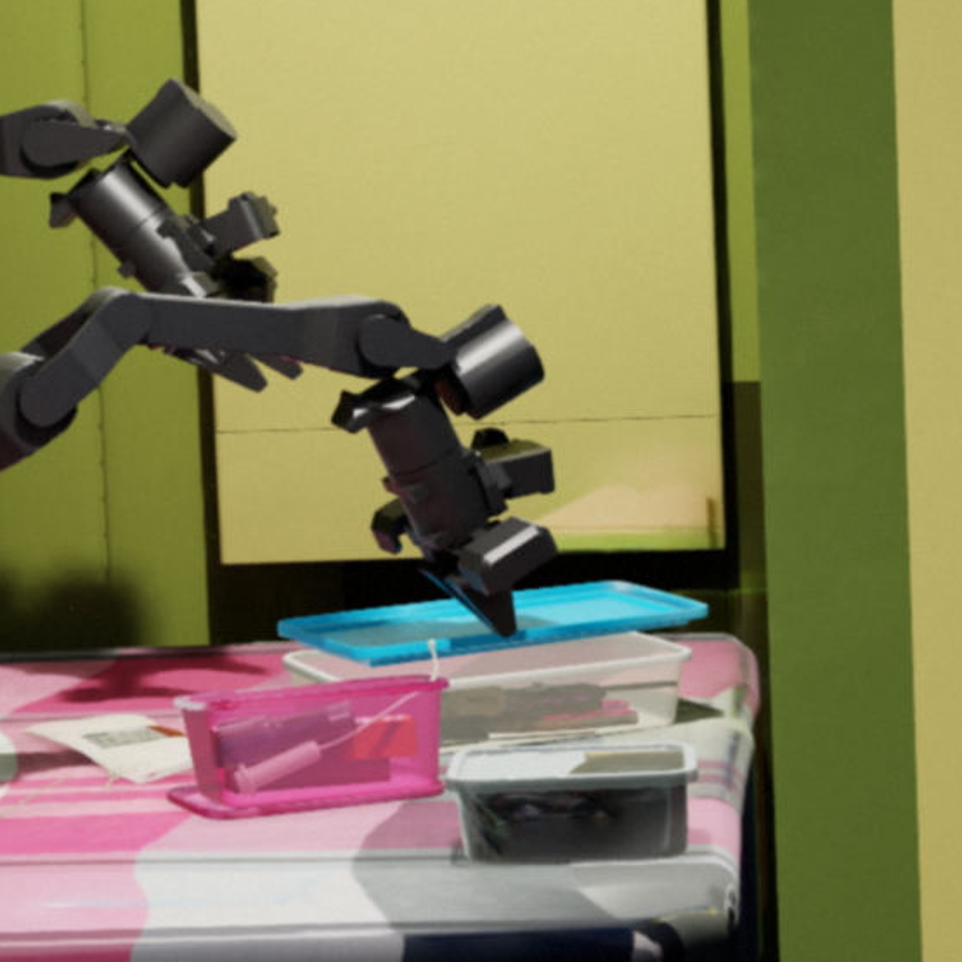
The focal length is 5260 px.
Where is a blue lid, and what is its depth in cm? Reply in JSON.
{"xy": [413, 621], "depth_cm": 395.5}
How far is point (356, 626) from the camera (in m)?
3.934
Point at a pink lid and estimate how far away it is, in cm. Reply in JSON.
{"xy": [189, 798], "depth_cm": 368.0}
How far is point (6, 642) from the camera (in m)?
4.477
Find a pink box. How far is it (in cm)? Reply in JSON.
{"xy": [290, 744], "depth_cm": 361.8}
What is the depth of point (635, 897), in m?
3.291
